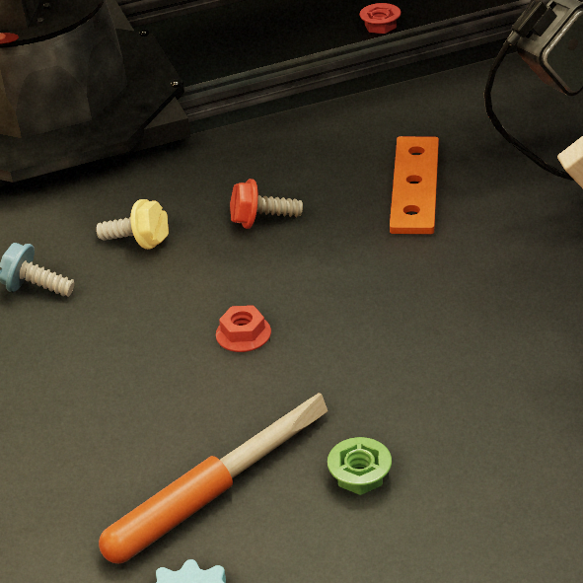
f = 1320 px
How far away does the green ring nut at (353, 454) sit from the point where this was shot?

roughly 711 mm

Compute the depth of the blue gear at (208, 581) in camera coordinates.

roughly 654 mm

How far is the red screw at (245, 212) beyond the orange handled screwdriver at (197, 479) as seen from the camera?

roughly 185 mm

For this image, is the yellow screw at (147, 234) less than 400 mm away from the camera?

no

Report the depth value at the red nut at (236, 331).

roughly 794 mm

